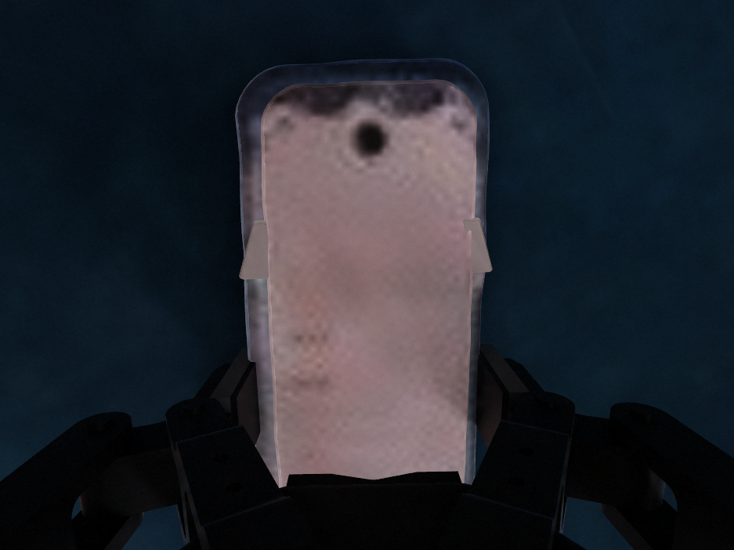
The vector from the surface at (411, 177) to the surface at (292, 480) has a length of 78 millimeters.
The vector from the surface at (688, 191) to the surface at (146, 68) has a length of 179 millimeters.
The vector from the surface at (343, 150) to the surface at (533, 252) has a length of 78 millimeters.
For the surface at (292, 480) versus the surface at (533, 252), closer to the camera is the surface at (292, 480).
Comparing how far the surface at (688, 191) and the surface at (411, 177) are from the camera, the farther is the surface at (688, 191).
